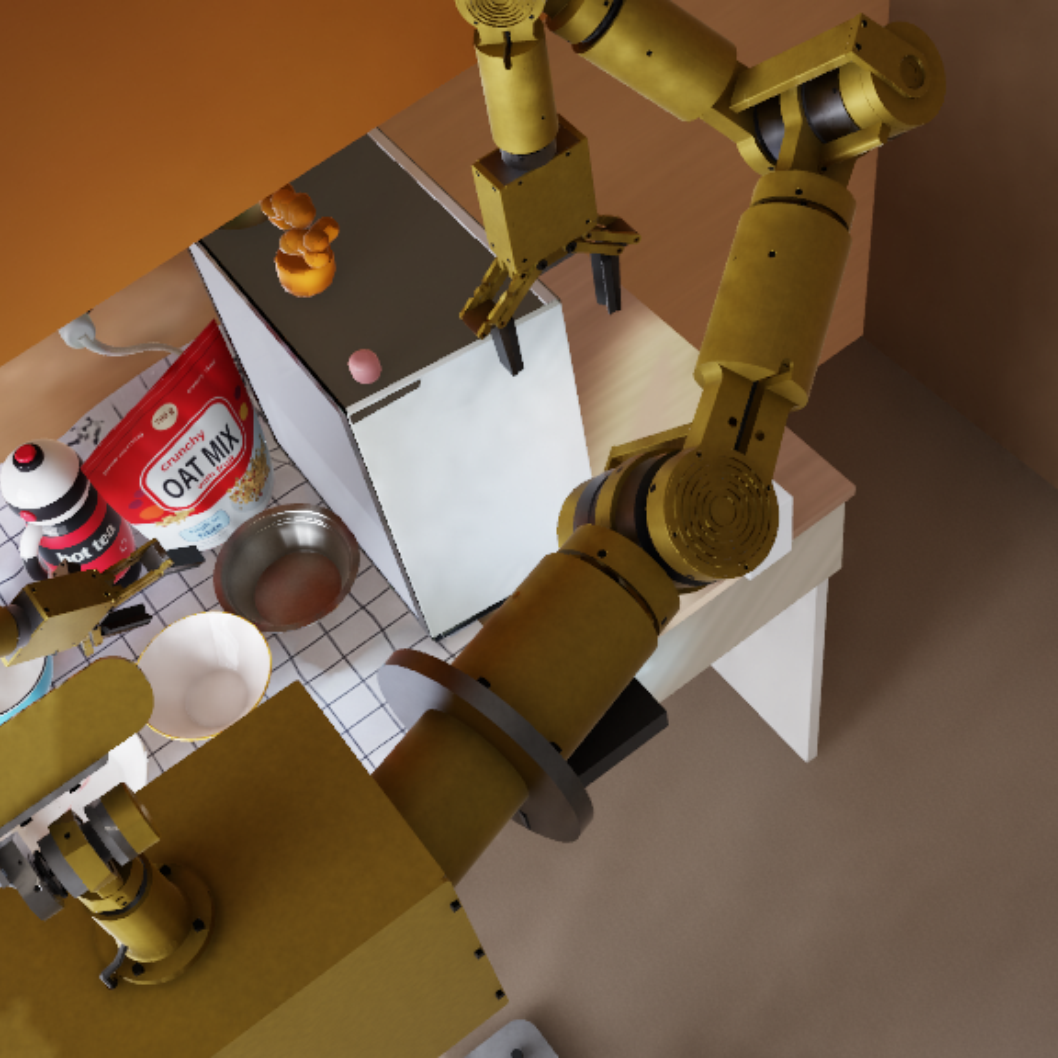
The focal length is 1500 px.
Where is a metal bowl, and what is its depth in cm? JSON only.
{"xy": [281, 548], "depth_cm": 174.1}
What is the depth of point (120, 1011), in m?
0.861
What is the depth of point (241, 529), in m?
1.714
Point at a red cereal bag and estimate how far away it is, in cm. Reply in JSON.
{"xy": [225, 474], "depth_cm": 171.9}
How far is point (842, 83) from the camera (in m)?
1.052
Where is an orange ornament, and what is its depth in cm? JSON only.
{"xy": [296, 256], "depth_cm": 136.8}
